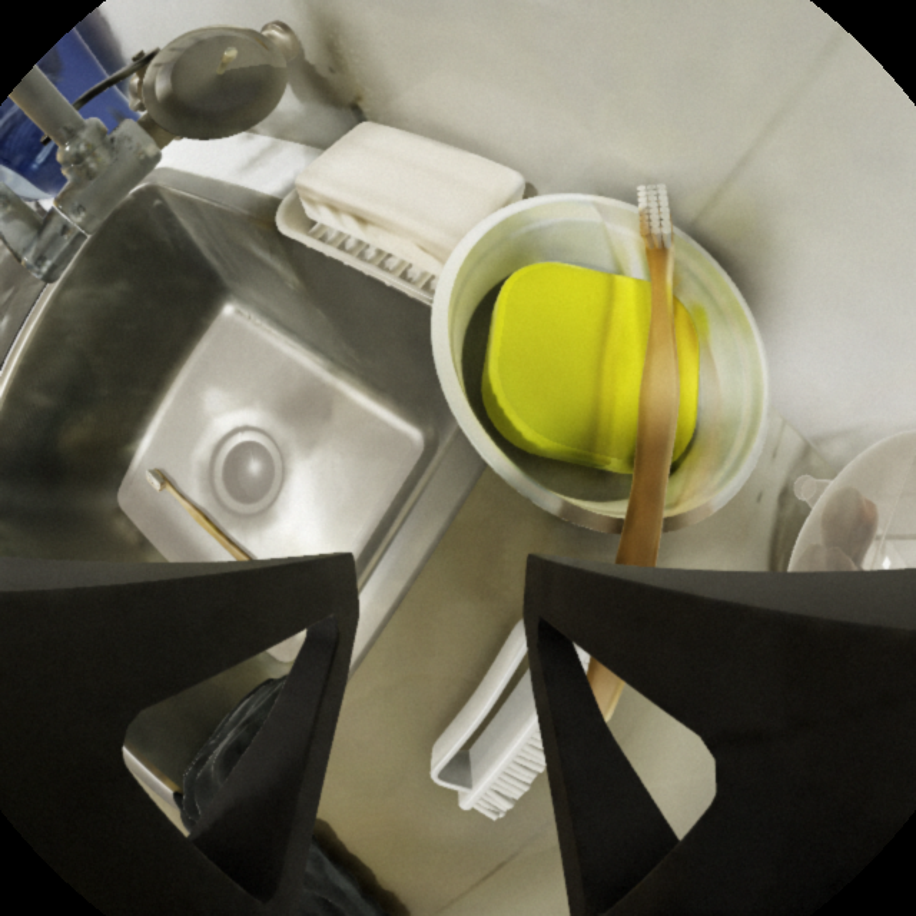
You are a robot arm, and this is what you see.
The approach depth from the fingertips to the translucent round container at [860, 494] is about 1 in.
In the wrist camera view, aligning the jaws with the grey metal tap at [216, 78] takes a move of 4 in left and 7 in up.
To line the gripper up with the white scrubbing brush at [507, 743], it needs to move 1 in right.
In the tool frame, the up-or-down offset from the tool line to the grey metal tap fitting at [53, 259] is 4 in up.
Aiming the tool tip at the translucent round container at [860, 494] without moving forward requires 6 in right and 0 in up.
